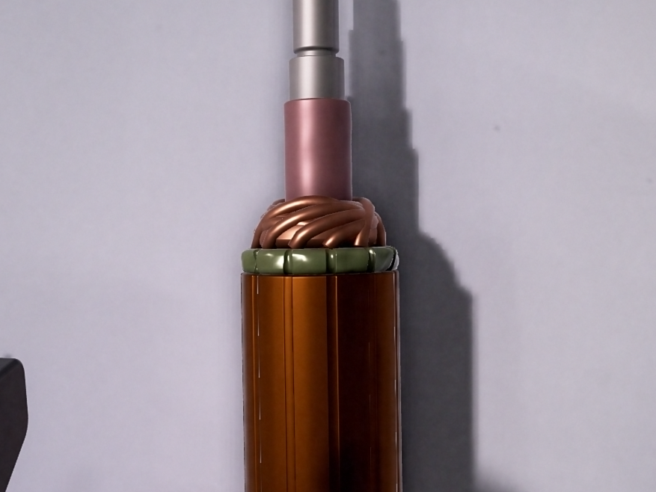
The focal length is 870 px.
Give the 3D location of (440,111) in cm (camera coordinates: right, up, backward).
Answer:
(2.5, 3.0, -19.3)

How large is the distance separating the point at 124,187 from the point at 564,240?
0.099m

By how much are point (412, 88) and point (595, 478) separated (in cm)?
9.6

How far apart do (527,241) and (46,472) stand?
0.390ft

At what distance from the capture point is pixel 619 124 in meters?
0.193

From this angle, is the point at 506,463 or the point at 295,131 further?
the point at 506,463

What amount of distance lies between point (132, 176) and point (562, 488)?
4.68 inches

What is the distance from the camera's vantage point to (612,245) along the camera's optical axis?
194mm

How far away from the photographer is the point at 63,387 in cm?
19.3

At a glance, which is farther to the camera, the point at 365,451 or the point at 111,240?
the point at 111,240

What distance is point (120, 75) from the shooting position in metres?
0.192

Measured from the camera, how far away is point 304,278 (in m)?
0.161

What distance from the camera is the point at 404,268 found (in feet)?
0.634

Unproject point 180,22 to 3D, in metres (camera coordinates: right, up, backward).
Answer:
(-0.032, 0.049, -0.192)

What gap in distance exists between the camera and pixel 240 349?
19.3 cm

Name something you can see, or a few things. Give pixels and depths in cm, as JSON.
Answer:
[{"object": "copper wound rotor", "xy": [294, 384], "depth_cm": 16.2}]

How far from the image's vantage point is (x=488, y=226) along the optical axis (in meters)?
0.193
